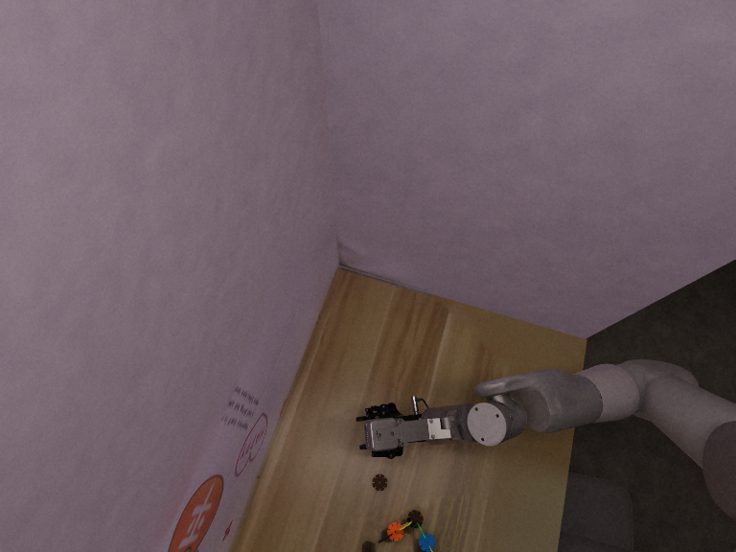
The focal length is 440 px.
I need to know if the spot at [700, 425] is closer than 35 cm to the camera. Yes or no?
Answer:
No
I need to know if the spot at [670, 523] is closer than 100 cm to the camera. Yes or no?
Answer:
No
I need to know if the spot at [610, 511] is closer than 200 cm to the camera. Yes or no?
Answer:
Yes
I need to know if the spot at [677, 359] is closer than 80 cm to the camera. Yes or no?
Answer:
No
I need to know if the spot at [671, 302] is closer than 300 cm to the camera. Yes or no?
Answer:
Yes
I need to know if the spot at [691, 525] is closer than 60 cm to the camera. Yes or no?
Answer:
No
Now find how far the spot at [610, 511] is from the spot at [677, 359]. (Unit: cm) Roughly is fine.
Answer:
80 cm
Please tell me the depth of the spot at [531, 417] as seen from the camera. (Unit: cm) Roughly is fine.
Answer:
66 cm
